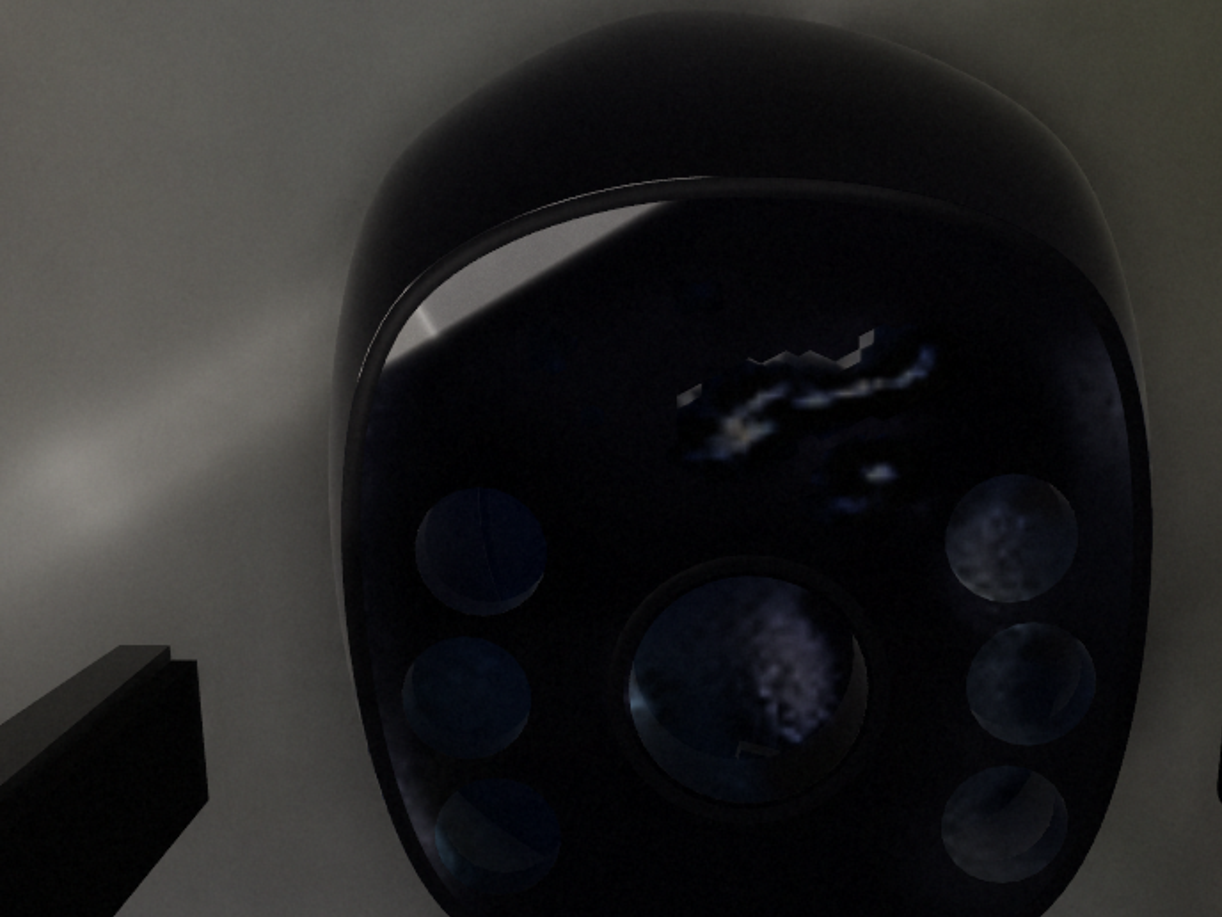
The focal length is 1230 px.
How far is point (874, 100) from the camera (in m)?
0.107
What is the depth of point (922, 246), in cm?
9.9
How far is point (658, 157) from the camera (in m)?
0.100
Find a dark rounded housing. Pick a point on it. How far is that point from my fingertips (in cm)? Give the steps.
Where the fingertips would meet: at (715, 727), depth ≈ 10.0 cm
Dark rounded housing: at (803, 574), depth ≈ 10.4 cm
Ahead = object depth - fingertip depth = 10.4 - 10.0 = 0.4 cm
Right of the fingertips ≈ 0.8 cm
Down from the fingertips ≈ -1.2 cm
Straight-line distance = sqrt(ahead^2 + right^2 + down^2) = sqrt(0.4^2 + 0.8^2 + (-1.2)^2) = 1.5 cm
